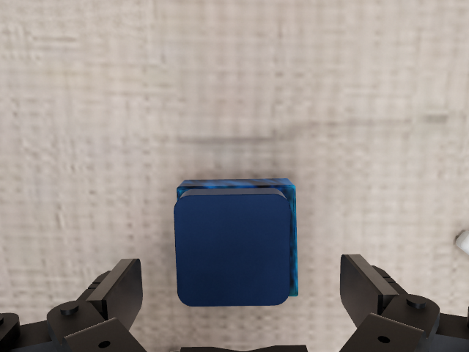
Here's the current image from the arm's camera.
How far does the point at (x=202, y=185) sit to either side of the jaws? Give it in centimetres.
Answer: Roughly 2.0 cm to the left.
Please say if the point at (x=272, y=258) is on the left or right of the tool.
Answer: For the point at (x=272, y=258), it's right.
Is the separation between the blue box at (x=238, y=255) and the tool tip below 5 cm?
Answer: Yes
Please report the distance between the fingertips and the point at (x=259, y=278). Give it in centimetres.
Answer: It's 2.7 cm.
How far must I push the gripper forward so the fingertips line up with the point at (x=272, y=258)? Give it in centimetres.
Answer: Close to 2.1 cm.
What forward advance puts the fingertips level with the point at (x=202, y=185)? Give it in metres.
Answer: Looks like 0.041 m.
